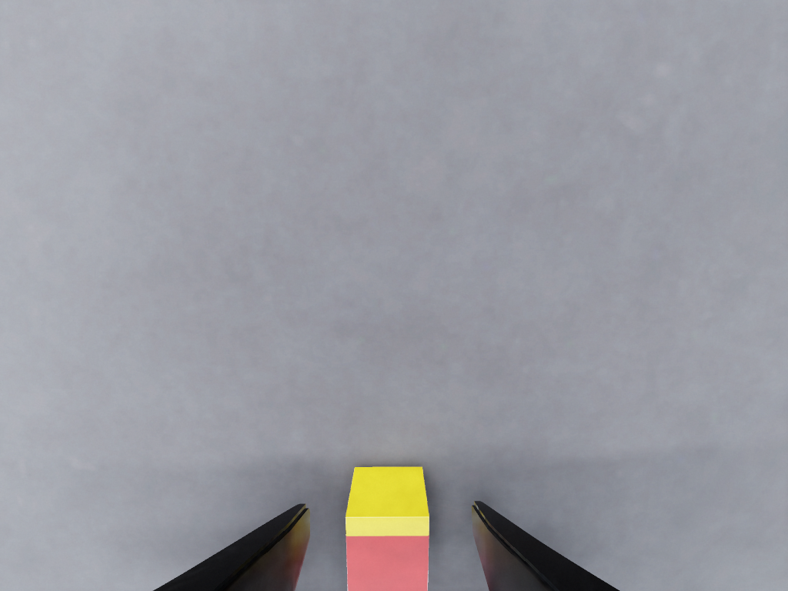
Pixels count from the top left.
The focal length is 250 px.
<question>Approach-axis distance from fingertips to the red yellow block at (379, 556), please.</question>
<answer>About 0.5 centimeters</answer>
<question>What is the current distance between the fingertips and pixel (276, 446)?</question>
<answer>About 5.0 centimeters</answer>
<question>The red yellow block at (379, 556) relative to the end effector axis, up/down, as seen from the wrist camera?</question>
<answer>1.8 centimeters down</answer>
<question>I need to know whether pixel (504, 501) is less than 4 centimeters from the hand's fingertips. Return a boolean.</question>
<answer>False</answer>
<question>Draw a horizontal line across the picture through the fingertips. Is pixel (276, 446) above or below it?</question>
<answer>Above</answer>
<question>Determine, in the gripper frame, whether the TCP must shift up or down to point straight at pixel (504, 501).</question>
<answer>Down</answer>
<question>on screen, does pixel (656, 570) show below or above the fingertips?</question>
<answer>Below</answer>
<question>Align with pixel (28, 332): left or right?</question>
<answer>Left</answer>
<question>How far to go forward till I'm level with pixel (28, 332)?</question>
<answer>About 1.3 centimeters</answer>
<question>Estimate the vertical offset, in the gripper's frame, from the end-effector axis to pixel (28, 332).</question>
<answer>5.1 centimeters up</answer>
